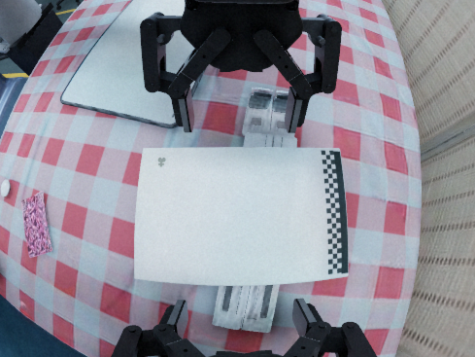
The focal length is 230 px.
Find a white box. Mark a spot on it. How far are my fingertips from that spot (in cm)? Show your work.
Where the fingertips would meet: pixel (240, 307), depth ≈ 16.6 cm
White box: pixel (184, 228), depth ≈ 18.3 cm
Forward = object depth − fingertip depth = 18.3 − 16.6 = 1.7 cm
Right of the fingertips ≈ -4.7 cm
Down from the fingertips ≈ -6.4 cm
Straight-line distance = √(forward² + right² + down²) = √(1.7² + (-4.7)² + (-6.4)²) = 8.1 cm
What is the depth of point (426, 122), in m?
0.45
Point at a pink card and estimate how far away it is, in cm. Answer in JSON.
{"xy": [30, 208], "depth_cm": 24.4}
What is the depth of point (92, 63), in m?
0.31
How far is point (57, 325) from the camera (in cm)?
20.1
